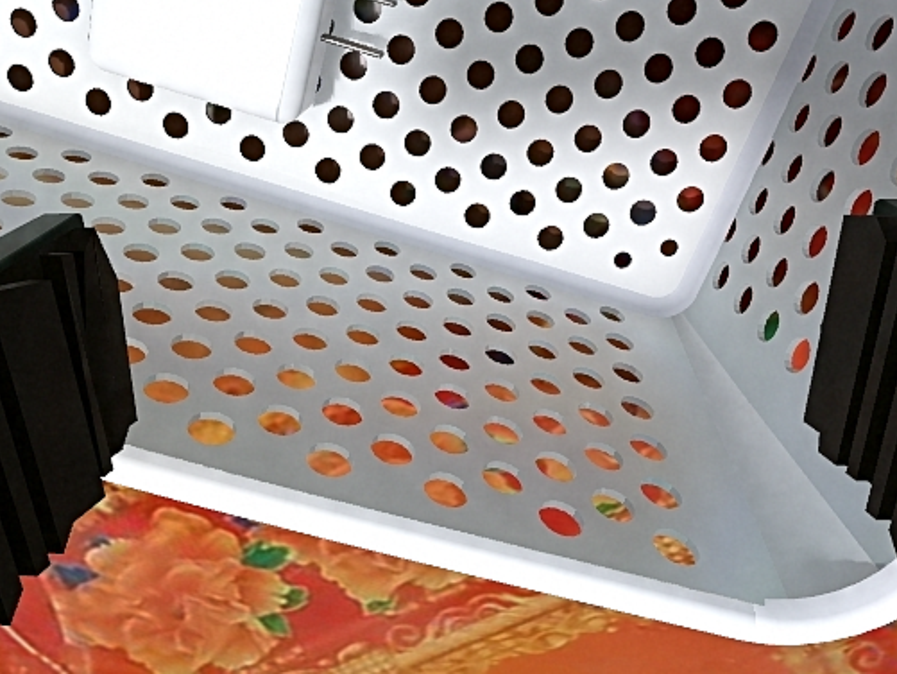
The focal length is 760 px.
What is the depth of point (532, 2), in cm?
20.0
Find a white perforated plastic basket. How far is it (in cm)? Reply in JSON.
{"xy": [736, 445], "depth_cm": 18.1}
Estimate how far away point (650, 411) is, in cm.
18.7
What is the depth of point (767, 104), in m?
0.21
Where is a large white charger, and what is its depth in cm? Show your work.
Position in the image: (221, 11)
Opposite edges: (87, 40), (348, 40)
Size in the image = 348 − 87 = 261 px
Actual size ≈ 6.3 cm
Depth = focal length × actual size / size in the image = 760 × 6.3 / 261 = 18.3 cm
